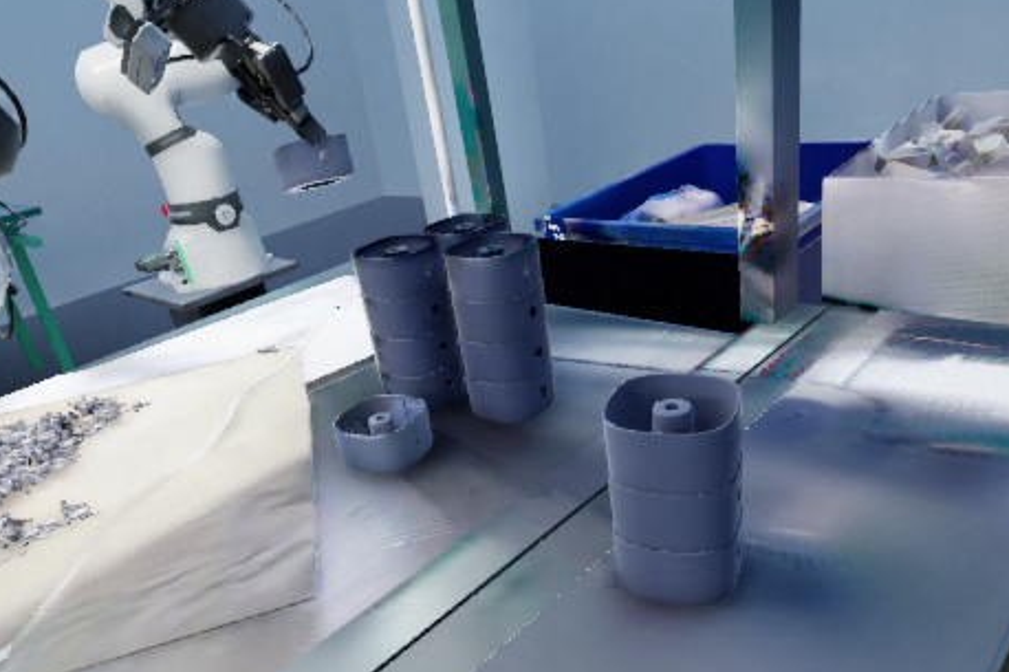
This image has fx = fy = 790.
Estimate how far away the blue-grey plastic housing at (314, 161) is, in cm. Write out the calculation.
Physical size ≈ 8.3 cm
Edge pixels: (275, 172), (350, 153)
Apparent size = sqrt((350 - 275)^2 + (172 - 153)^2) = 77 px
Distance = focal length * physical size / apparent size = 790 * 8.3 / 77 = 85.2 cm
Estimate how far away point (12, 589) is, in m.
0.66
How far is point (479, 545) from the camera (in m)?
0.61
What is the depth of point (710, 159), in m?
1.60
